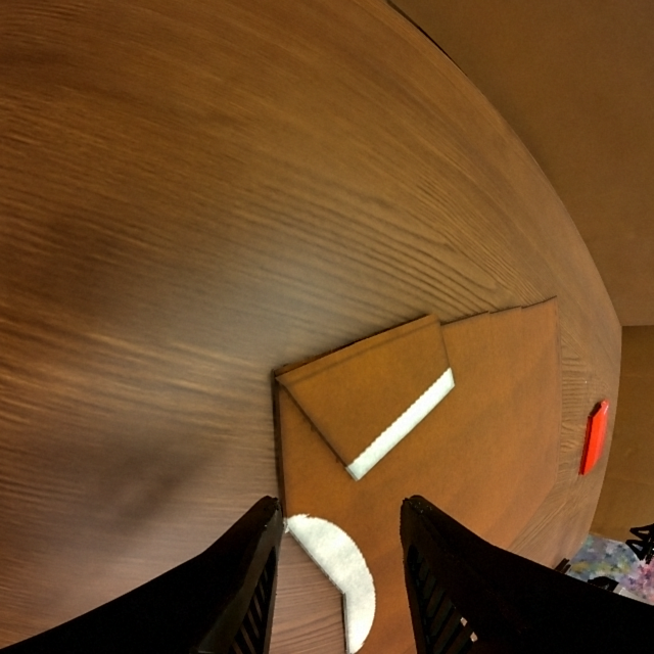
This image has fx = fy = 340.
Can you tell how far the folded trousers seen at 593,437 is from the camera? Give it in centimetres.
55.3 cm.

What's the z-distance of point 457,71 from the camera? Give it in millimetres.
295 mm.

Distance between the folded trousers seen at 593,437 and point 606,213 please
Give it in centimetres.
46.7 cm.

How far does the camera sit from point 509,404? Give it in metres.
0.302 m.

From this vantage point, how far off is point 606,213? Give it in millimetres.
447 mm.

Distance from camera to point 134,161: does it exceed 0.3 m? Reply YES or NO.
NO.

